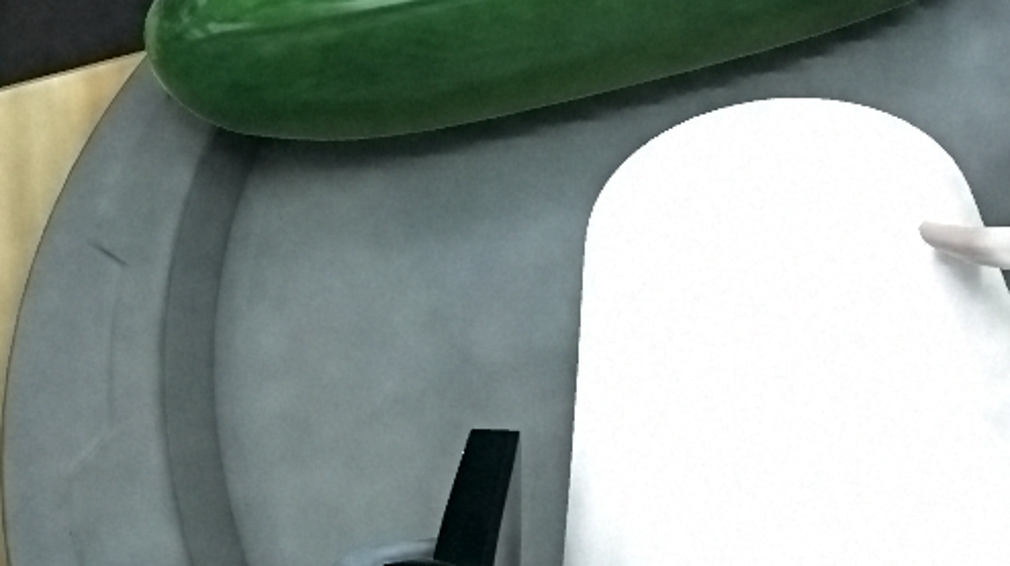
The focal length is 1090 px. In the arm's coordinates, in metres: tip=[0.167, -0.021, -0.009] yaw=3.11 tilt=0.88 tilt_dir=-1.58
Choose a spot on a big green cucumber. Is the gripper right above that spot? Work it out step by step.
Big green cucumber: at (260, 60)
Where the gripper would land: (792, 509)
Gap right in the picture ≈ -0.098 m
Gap up in the picture ≈ 0.074 m
Picture right, in the arm's axes = (cos(yaw), sin(yaw)) = (cos(3.11), sin(3.11)) = (-1.000, 0.032)
Picture up, in the arm's axes = (-sin(yaw), cos(yaw)) = (-0.032, -1.000)
Move = gap right × picture right + gap up × picture up = -0.098 × (-1.000, 0.032) + 0.074 × (-0.032, -1.000) = (0.096, -0.077) m
Goal = tip + move = (0.167, -0.021) + (0.096, -0.077) = (0.263, -0.098) m
Distance to move = √(0.096² + (-0.077)²) = 0.123 m
Lined up (within 0.02 m)? 0.123 ≥ 0.02, so no
